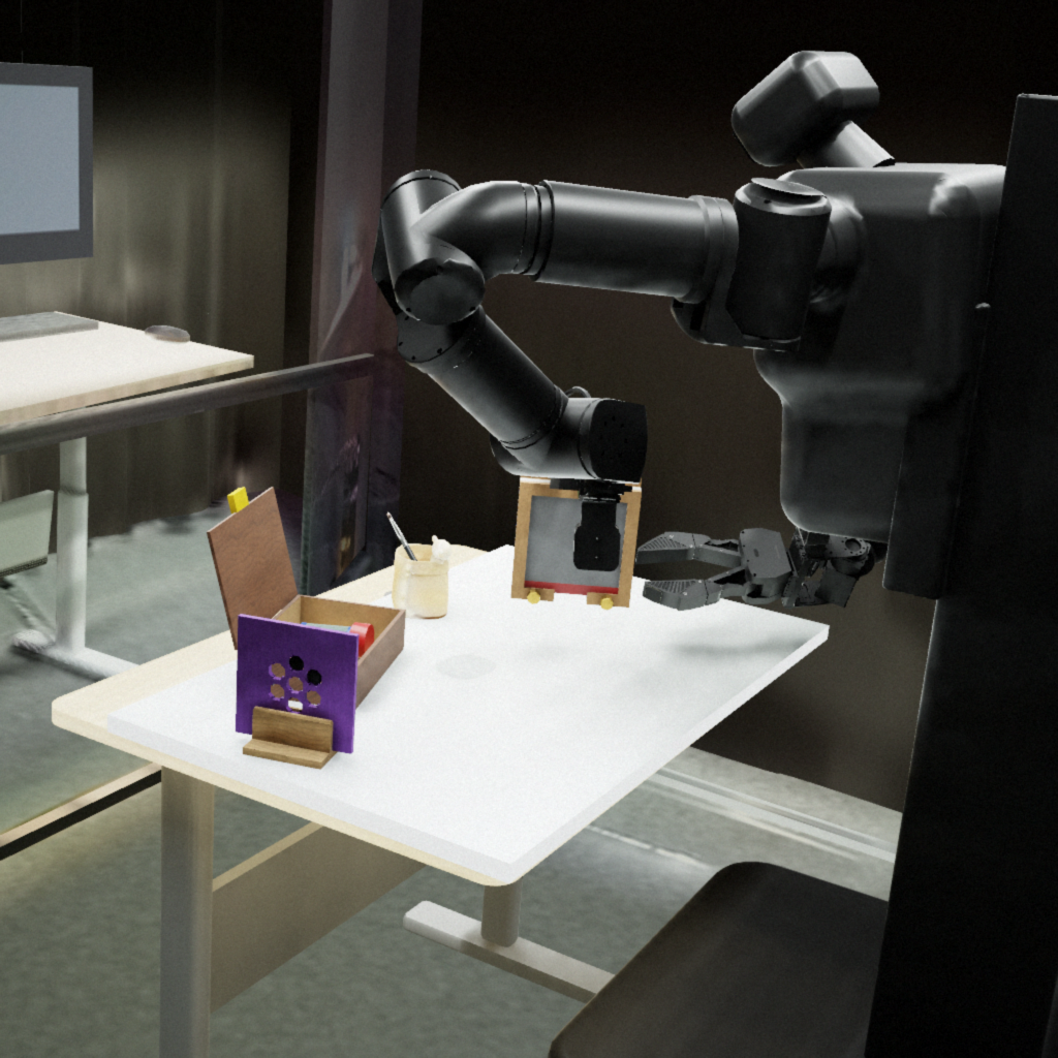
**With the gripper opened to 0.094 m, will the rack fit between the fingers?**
Yes

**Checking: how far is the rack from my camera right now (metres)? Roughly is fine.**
1.5

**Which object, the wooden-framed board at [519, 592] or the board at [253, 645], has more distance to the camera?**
wooden-framed board

